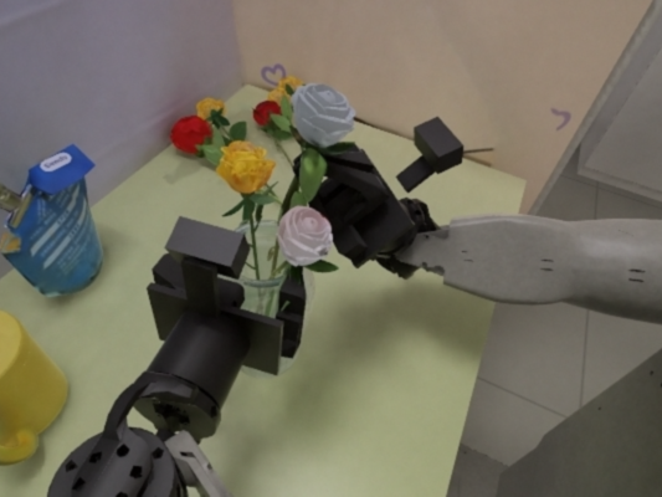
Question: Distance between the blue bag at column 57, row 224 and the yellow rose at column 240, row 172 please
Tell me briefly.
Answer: Roughly 28 centimeters in a straight line.

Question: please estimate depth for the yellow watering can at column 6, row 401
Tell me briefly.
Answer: Approximately 39 centimeters.

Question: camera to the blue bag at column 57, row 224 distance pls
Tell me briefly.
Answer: Roughly 50 centimeters.

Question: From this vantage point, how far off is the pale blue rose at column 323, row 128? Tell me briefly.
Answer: Maybe 30 centimeters.

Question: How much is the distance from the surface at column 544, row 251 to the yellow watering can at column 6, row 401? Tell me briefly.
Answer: Straight line: 52 centimeters.

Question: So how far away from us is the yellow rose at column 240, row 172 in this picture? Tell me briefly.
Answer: The depth is 37 centimeters.

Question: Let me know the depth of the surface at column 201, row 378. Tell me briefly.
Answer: Maybe 28 centimeters.

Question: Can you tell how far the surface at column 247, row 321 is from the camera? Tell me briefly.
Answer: 31 centimeters from the camera.

